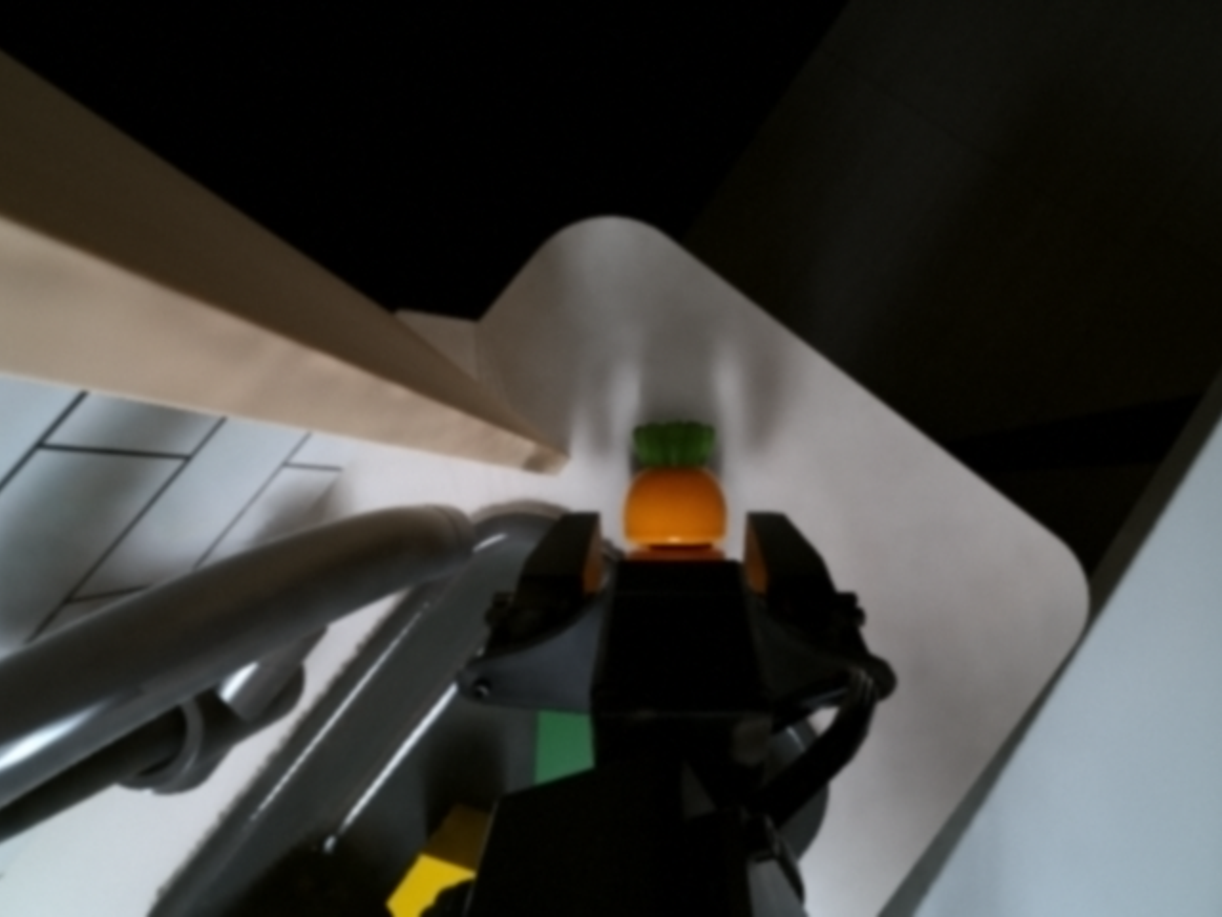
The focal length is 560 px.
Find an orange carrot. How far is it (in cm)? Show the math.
Location: (686, 524)
Opposite edges: (628, 490), (721, 490)
Apparent size = 721 - 628 = 93 px
True size ≈ 3.3 cm
Distance from the camera = focal length × true size / apparent size = 560 × 3.3 / 93 = 19.9 cm
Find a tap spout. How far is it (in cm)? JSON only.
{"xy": [2, 786], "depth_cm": 8.2}
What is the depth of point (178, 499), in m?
0.158
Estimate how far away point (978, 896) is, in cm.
32.3
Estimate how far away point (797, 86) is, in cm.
82.2
